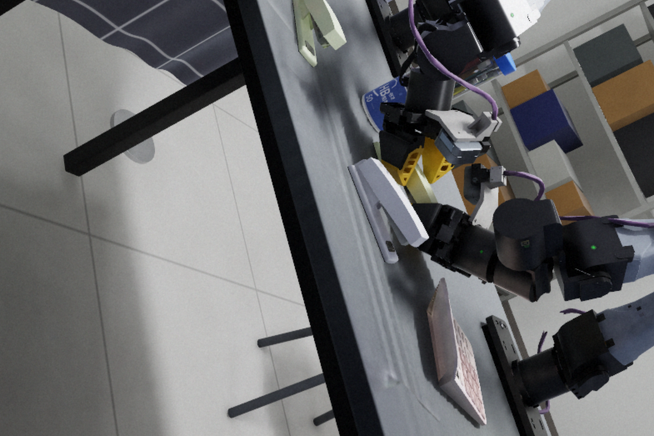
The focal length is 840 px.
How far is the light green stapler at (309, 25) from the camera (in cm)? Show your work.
True size ≈ 5.3 cm
Edge pixels: (295, 33), (334, 13)
Size in the image = √((334 - 295)² + (33 - 13)²) = 44 px
Distance from the camera = focal length × true size / size in the image = 840 × 5.3 / 44 = 101.2 cm
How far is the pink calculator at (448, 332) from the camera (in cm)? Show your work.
True size ≈ 14.4 cm
Edge pixels: (439, 283), (464, 409)
Size in the image = √((464 - 439)² + (409 - 283)²) = 128 px
Distance from the camera = focal length × true size / size in the image = 840 × 14.4 / 128 = 94.5 cm
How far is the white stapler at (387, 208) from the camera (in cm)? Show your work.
True size ≈ 11.0 cm
Edge pixels: (364, 159), (405, 245)
Size in the image = √((405 - 364)² + (245 - 159)²) = 95 px
Distance from the camera = focal length × true size / size in the image = 840 × 11.0 / 95 = 97.3 cm
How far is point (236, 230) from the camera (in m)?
2.27
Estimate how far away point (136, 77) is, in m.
2.15
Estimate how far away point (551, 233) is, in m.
0.91
